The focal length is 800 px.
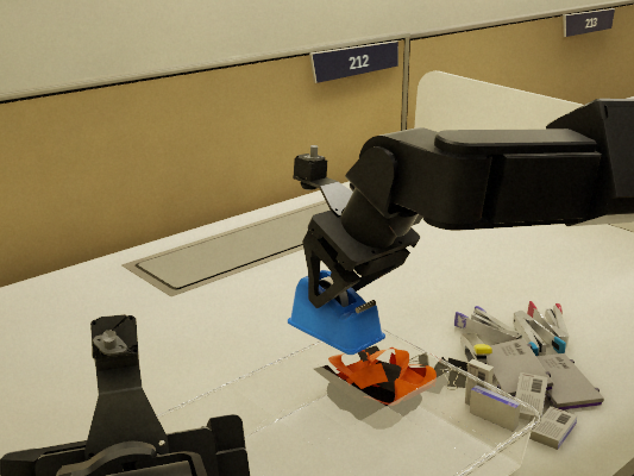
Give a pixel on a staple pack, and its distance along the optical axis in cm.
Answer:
[556,421], 82.9 cm

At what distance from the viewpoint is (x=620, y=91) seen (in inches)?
89.00

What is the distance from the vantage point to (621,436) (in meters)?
0.824

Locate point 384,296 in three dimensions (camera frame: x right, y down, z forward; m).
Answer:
(0.095, 0.082, 1.116)

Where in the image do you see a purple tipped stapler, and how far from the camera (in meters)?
(493, 327), 0.994 meters

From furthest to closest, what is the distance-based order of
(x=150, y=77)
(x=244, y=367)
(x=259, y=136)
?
(x=259, y=136), (x=150, y=77), (x=244, y=367)

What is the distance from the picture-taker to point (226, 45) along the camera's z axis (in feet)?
4.874

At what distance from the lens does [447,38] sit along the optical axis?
1.700 m

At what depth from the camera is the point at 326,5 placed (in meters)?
1.615

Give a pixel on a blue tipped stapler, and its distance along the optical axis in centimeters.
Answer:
(535,334), 98.4 centimeters

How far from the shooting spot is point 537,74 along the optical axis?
196.0 centimetres

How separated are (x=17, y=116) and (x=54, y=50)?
0.193 meters

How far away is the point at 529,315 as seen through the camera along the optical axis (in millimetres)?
1052

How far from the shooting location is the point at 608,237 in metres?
1.304

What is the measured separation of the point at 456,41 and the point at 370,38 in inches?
10.83

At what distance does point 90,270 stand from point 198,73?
0.362 meters

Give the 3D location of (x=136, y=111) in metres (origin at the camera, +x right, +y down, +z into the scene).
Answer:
(-0.280, -0.197, 1.248)

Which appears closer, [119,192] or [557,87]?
[119,192]

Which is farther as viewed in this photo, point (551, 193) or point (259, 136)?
point (259, 136)

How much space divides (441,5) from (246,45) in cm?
56.3

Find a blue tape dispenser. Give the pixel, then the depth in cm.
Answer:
(336, 326), 79.9 cm
